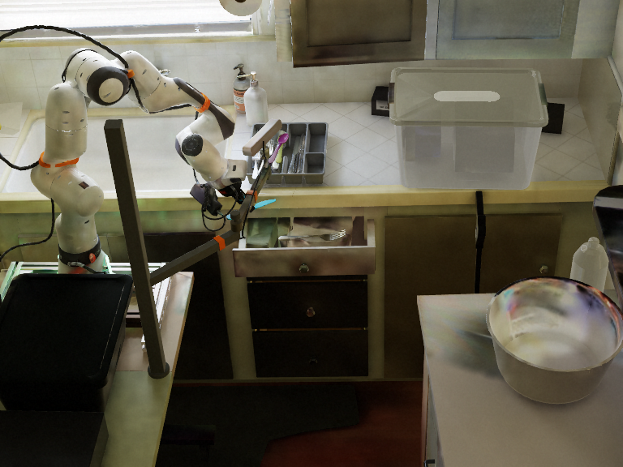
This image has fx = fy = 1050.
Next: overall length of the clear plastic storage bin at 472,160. About 0.41 m.
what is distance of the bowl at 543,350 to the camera About 2.75 m.
